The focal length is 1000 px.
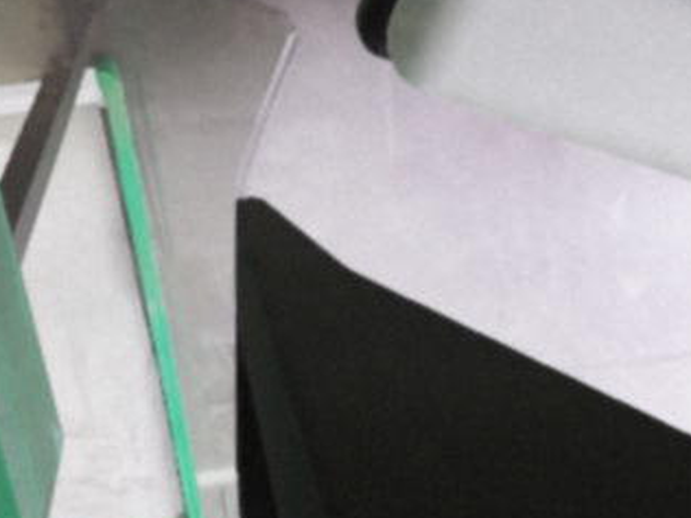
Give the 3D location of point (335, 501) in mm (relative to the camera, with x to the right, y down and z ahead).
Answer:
(0, 8, 37)

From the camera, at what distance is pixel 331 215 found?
0.982 metres

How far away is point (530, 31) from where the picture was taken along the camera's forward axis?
68.8 cm

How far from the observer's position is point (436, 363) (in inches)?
2.05

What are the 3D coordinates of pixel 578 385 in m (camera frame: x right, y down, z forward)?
(0.011, 0.006, 0.050)

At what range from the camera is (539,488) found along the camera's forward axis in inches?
1.52

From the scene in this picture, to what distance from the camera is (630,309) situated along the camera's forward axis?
1080 millimetres

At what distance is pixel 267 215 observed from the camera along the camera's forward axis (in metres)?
0.092

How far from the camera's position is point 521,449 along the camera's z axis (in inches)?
1.66

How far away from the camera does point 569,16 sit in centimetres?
68.5

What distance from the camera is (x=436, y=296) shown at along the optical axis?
3.433 feet
